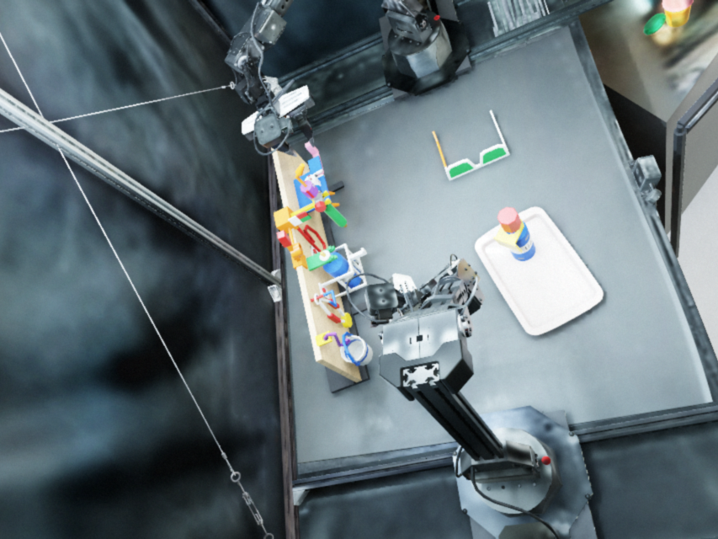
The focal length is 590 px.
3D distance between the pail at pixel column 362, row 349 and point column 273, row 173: 55 cm
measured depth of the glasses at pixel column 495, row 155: 121 cm
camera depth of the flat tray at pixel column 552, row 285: 107 cm
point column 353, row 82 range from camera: 148 cm
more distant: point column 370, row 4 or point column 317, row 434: point column 370, row 4
